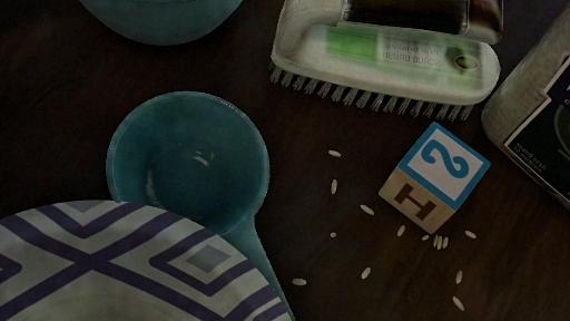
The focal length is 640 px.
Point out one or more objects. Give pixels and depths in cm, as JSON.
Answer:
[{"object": "wooden letter block", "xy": [434, 159], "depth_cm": 26.6}, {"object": "brush", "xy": [375, 54], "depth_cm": 29.1}]

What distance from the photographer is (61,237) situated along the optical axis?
22.9 centimetres

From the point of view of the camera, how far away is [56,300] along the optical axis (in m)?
0.244

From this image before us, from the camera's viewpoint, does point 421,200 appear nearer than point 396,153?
Yes

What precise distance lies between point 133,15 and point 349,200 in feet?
0.400

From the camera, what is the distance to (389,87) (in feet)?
0.938

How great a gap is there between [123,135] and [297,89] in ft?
0.310

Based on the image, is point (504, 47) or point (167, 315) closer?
point (167, 315)

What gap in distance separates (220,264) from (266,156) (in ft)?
0.159

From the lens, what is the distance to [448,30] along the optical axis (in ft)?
0.863

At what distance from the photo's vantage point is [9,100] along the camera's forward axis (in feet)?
0.936

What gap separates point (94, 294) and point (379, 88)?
5.83 inches

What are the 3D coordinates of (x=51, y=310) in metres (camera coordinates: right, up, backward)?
(-0.089, -0.057, -0.245)

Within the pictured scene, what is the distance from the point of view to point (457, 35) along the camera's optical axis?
0.265 meters

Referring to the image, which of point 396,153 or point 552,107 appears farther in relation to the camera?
point 396,153

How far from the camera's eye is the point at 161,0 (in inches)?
9.95

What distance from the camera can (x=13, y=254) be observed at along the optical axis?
0.225 m

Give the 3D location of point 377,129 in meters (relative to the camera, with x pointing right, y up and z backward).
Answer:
(0.044, 0.015, -0.307)
